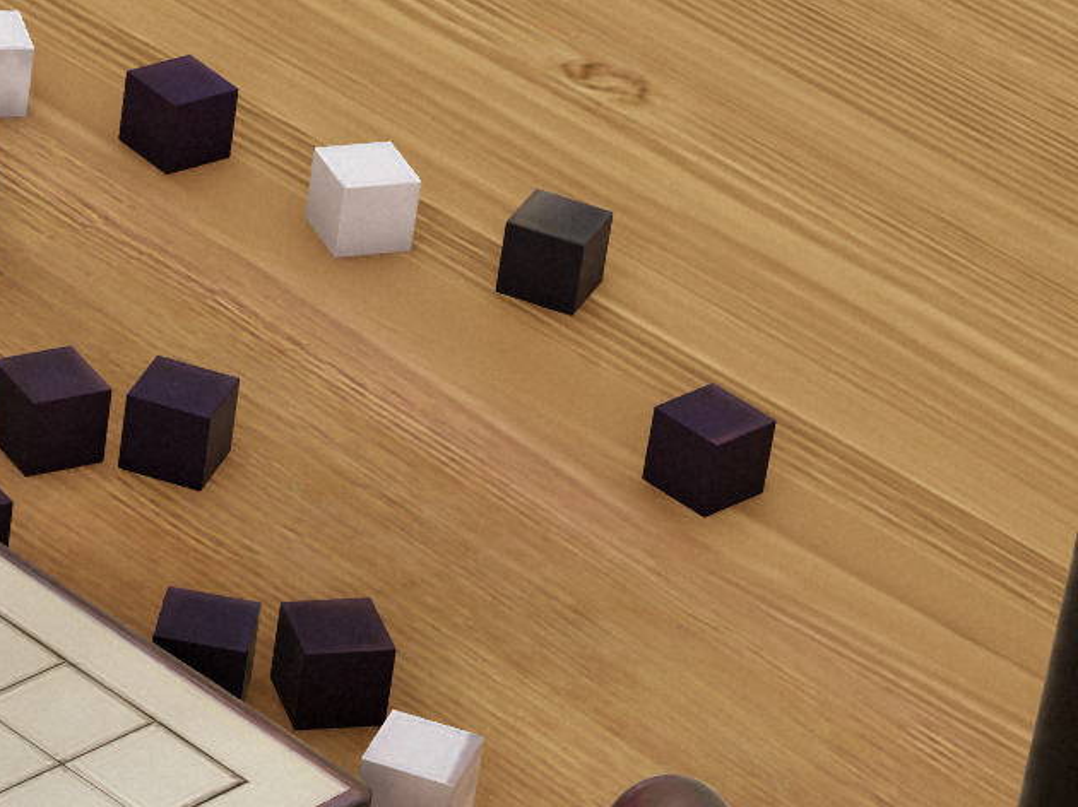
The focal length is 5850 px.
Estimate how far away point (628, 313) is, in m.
0.749
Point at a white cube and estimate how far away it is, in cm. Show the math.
Location: (365, 216)
Opposite edges: (358, 143), (367, 254)
Span in the image = √((367 − 358)² + (254 − 143)²) = 111 px
True span ≈ 1.5 cm
Distance = focal length × true span ÷ span in the image = 5850 × 1.5 ÷ 111 = 79.1 cm
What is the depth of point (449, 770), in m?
0.635
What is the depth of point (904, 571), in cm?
70.2
